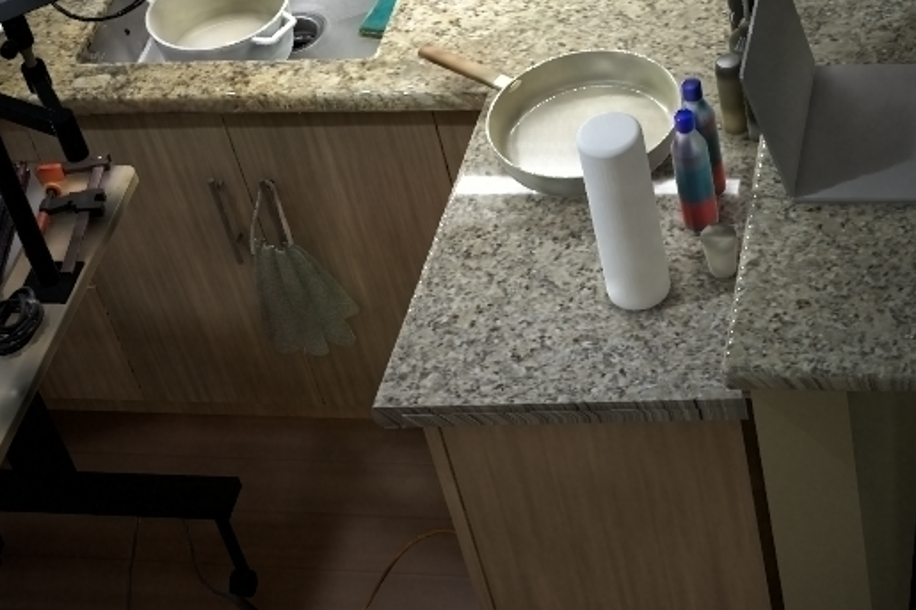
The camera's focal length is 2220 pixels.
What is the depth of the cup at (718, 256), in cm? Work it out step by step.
Physical size ~ 7.4 cm
Edges: (718, 222), (718, 276)
Size in the image = 276 - 222 = 54 px
Depth = focal length * physical size / size in the image = 2220 * 7.4 / 54 = 304.2 cm
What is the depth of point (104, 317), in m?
4.00
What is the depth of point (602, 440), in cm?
297.7
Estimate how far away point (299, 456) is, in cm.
412.6
